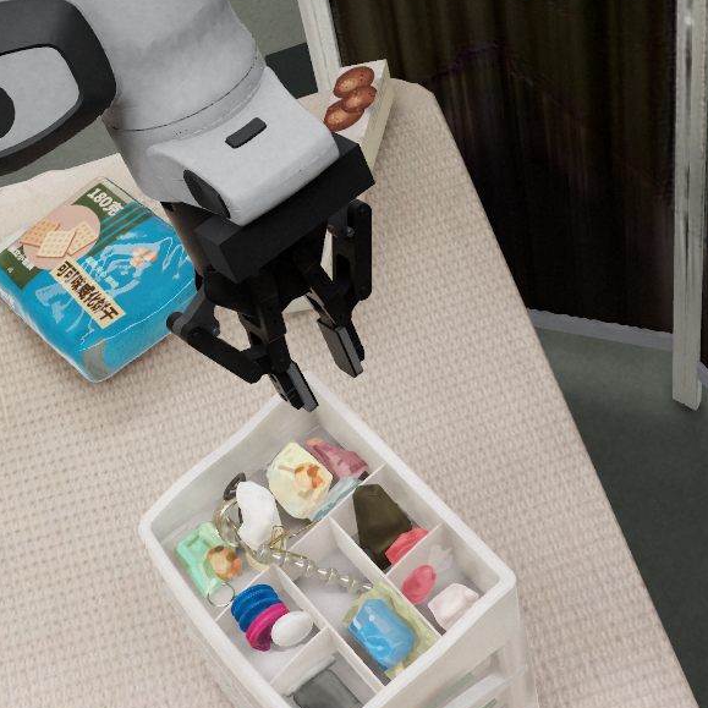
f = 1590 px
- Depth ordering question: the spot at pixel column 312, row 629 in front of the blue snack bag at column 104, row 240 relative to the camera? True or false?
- True.
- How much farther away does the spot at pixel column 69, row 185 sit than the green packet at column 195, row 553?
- My estimate is 49 cm.
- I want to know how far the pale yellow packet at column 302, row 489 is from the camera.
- The camera is 102 cm from the pale yellow packet at column 302, row 489.
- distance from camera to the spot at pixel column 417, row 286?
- The camera is 138 cm from the spot at pixel column 417, row 286.
